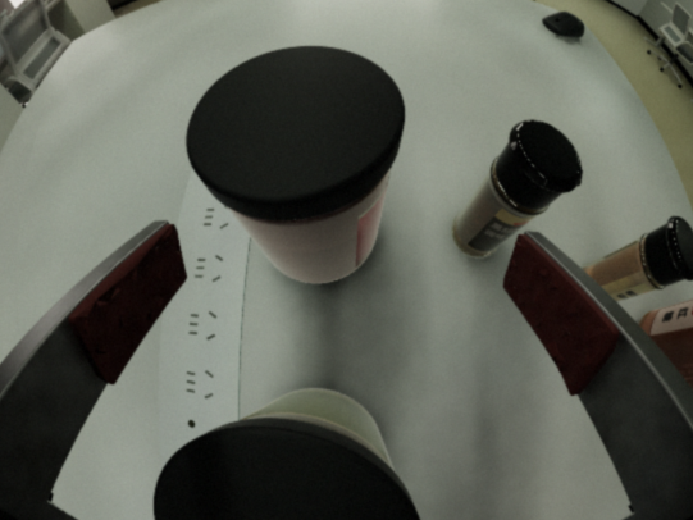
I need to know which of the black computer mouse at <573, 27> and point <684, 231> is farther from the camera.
the black computer mouse at <573, 27>
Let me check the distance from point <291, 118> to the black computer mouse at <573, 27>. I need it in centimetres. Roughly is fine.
56cm
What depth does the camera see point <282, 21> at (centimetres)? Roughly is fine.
31cm
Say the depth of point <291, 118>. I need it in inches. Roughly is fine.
4in
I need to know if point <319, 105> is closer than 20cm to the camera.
yes
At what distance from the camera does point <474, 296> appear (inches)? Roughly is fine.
8in
